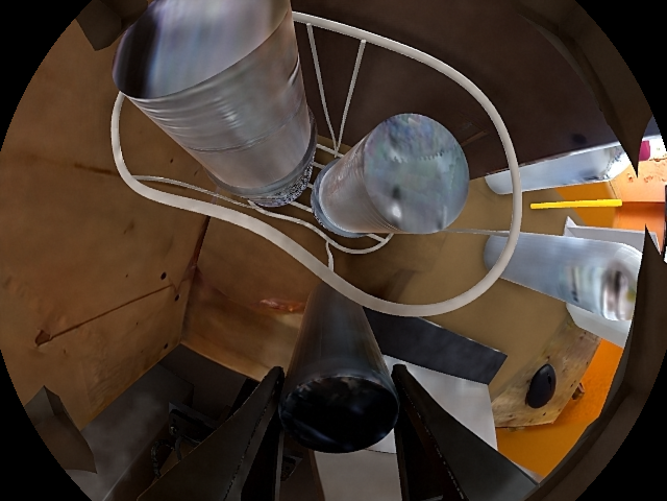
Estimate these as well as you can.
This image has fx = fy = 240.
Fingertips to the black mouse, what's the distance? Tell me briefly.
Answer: 41.4 centimetres, roughly.
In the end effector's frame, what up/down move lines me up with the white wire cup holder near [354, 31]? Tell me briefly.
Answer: Move 13.0 centimetres up.
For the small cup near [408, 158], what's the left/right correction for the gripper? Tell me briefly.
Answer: From here, 2.4 centimetres right.
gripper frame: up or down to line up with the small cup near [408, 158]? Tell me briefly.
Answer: The gripper should go up.
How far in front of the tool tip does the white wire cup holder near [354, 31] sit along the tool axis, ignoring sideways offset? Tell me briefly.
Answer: 2.3 centimetres in the pointing direction.
